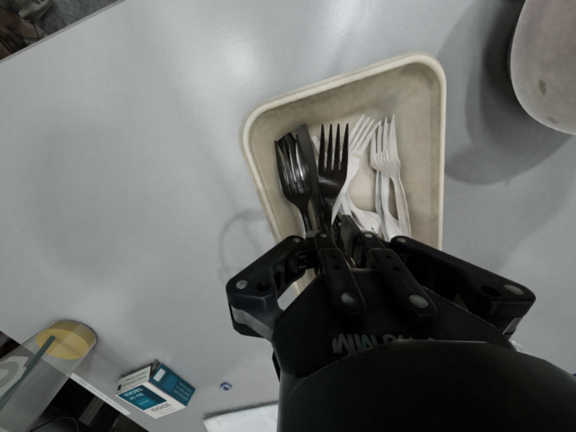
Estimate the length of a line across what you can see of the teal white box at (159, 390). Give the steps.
Actual size ≈ 10.2 cm
Endpoints: (131, 374), (186, 406)
Size in pixels = √((186 − 131)² + (406 − 374)²) = 64 px
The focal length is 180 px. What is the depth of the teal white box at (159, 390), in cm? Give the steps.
Distance from the camera = focal length × actual size ÷ size in pixels = 180 × 10.2 ÷ 64 = 28.7 cm
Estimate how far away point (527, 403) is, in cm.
2.7
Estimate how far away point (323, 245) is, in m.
0.113
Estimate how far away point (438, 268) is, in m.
0.098
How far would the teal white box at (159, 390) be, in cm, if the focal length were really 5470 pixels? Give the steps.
Distance from the camera = focal length × actual size ÷ size in pixels = 5470 × 10.2 ÷ 64 = 871.8 cm
